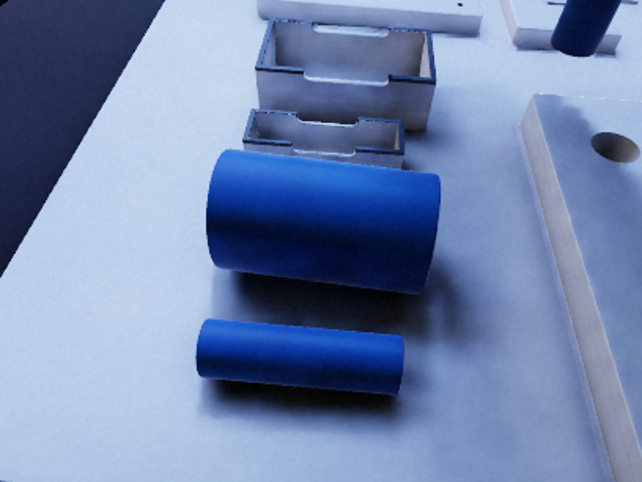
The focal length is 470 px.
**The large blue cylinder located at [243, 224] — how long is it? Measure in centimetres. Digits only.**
5.7

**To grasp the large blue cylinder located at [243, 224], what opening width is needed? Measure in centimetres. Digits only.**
3.2

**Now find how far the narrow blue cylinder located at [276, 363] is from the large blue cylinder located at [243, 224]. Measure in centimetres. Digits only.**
3.6

